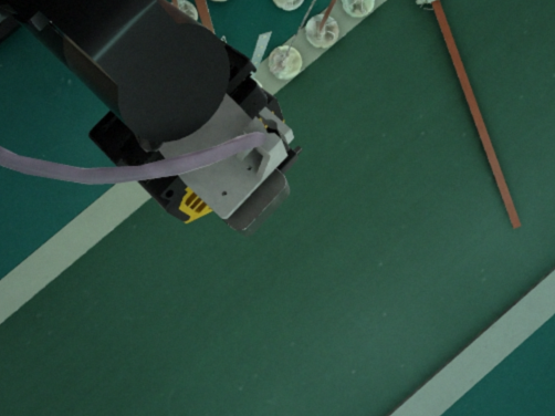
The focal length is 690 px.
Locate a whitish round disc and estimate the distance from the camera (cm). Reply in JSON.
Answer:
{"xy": [290, 61], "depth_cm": 80.7}

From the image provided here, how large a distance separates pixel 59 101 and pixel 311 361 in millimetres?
426

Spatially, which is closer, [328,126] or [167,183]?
[167,183]

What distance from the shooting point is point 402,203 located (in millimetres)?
832

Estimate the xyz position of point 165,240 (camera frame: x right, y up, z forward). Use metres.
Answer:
(-0.133, -0.039, 0.815)

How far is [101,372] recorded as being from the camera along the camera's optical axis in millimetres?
808

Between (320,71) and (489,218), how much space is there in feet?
0.89

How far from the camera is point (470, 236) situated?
836mm

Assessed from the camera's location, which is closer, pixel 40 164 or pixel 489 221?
pixel 40 164

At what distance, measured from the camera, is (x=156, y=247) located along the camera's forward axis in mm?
814

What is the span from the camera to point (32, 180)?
79.8cm

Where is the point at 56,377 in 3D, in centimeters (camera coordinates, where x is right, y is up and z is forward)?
(-25.8, -19.8, 80.5)

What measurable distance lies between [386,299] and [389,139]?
0.19 meters

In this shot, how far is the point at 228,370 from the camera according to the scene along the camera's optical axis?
0.82 metres

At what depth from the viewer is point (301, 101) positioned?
32.55 inches

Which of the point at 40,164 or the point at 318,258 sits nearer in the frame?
the point at 40,164

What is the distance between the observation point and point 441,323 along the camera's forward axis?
2.730ft

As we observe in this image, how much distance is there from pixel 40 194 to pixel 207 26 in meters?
0.28
